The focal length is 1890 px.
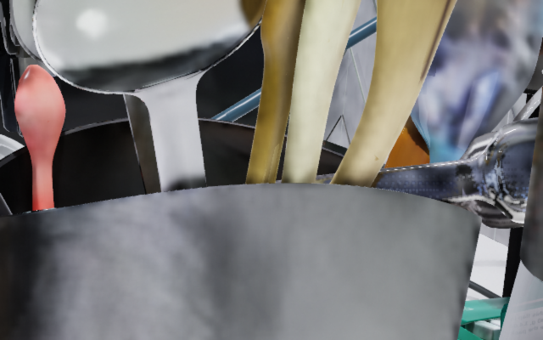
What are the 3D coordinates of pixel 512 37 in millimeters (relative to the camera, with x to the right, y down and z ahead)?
(99, -54, 776)

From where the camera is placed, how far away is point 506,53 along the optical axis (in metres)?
0.774

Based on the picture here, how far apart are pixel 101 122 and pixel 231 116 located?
40.4cm

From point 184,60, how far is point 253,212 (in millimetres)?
74

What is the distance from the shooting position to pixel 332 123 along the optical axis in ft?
5.590

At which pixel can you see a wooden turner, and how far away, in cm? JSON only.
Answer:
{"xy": [315, 58], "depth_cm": 63.0}

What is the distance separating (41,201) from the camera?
727mm

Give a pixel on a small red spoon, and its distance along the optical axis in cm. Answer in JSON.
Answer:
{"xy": [40, 136], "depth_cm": 72.3}

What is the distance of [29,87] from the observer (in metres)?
0.719

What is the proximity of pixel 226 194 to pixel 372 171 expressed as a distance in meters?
0.060

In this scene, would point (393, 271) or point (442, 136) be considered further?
point (442, 136)

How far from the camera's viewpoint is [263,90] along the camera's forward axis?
638mm

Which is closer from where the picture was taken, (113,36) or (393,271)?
(113,36)

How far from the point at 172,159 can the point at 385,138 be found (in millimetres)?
80

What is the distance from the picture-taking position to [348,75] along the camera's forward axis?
1.674 metres

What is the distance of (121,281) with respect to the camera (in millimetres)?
656

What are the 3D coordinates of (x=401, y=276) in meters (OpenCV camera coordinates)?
(0.048, 0.039, 0.697)

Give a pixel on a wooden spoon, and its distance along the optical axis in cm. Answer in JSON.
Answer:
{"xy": [424, 27], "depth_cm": 65.5}

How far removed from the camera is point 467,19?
77.6 cm

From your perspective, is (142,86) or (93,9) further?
(142,86)
